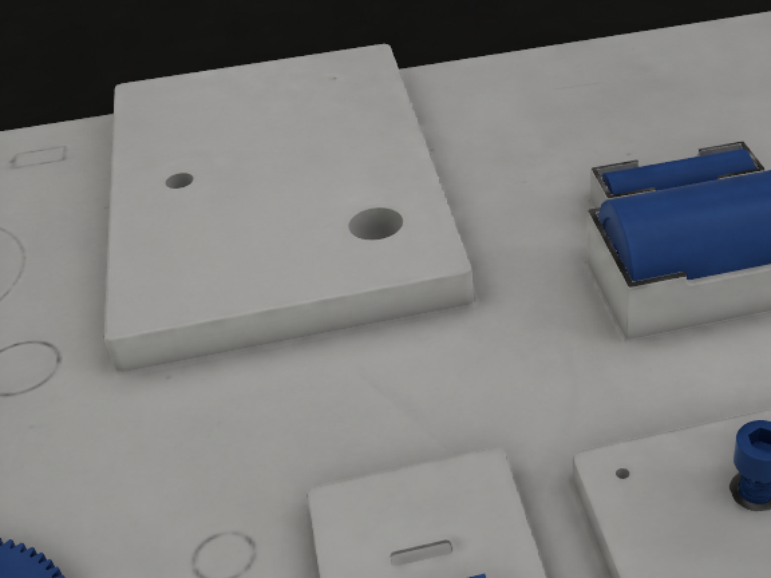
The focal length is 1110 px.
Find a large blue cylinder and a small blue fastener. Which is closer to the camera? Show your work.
Large blue cylinder: pixel (673, 242), depth ~ 31.0 cm
Small blue fastener: pixel (768, 444), depth ~ 25.9 cm
Depths: 25.9 < 31.0
Answer: small blue fastener
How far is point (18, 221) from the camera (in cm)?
37.8
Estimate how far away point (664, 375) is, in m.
0.309
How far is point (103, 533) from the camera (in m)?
0.274
